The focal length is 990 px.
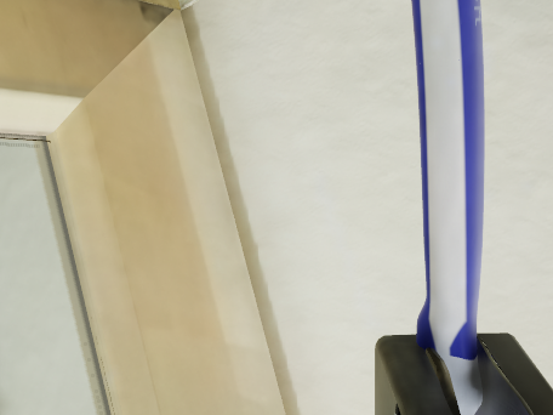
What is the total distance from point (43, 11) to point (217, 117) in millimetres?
113

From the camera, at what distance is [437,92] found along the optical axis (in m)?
0.147

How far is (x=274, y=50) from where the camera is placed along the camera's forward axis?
1.517 feet

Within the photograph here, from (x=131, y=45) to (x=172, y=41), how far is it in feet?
0.104

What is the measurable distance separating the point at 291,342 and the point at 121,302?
0.340 feet

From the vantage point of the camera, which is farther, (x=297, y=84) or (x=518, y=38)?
(x=297, y=84)

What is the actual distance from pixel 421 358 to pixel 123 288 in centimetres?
24.7

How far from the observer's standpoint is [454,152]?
0.485ft

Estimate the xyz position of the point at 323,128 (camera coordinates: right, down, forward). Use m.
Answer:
(0.021, -0.036, 0.449)

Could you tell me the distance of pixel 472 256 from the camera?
0.153m

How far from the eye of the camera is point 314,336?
1.483ft

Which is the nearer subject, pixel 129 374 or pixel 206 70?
pixel 129 374

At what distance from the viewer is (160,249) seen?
0.409 m

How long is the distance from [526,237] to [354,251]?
3.05 inches

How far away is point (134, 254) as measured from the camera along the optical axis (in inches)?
15.55

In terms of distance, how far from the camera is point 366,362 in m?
0.438

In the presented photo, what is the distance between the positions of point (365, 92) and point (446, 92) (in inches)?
11.50

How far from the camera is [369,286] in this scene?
0.436 m

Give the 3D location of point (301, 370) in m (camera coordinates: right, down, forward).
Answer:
(0.011, 0.075, 0.456)

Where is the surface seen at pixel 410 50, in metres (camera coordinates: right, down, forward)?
(0.056, -0.066, 0.425)
